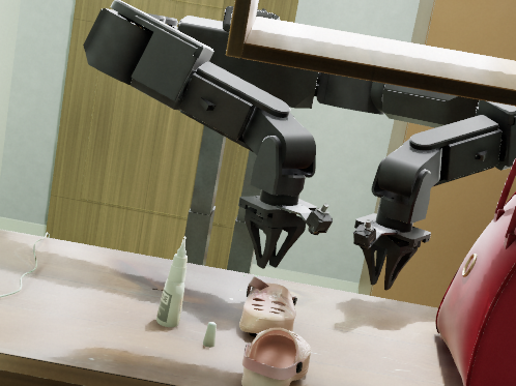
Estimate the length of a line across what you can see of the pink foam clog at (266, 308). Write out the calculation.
Real size ≈ 7.3 cm
Edge pixels: (244, 304), (295, 315)
Size in the image = √((295 − 244)² + (315 − 304)²) = 52 px
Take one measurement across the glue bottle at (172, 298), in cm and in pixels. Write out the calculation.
Real size ≈ 11.2 cm
Edge pixels: (166, 326), (185, 249)
Size in the image = √((185 − 166)² + (326 − 249)²) = 79 px
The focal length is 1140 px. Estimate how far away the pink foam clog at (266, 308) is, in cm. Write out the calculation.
Distance from the camera = focal length × real size ÷ size in the image = 1140 × 7.3 ÷ 52 = 160.0 cm
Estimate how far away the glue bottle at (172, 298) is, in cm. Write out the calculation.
Distance from the camera = focal length × real size ÷ size in the image = 1140 × 11.2 ÷ 79 = 161.6 cm
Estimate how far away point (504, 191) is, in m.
1.579
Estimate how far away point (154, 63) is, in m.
1.690
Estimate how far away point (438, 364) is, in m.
1.622
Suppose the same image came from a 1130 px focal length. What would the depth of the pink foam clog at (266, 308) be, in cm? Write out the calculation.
Distance from the camera = focal length × real size ÷ size in the image = 1130 × 7.3 ÷ 52 = 158.6 cm
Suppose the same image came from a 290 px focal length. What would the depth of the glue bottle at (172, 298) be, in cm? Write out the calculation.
Distance from the camera = focal length × real size ÷ size in the image = 290 × 11.2 ÷ 79 = 41.1 cm
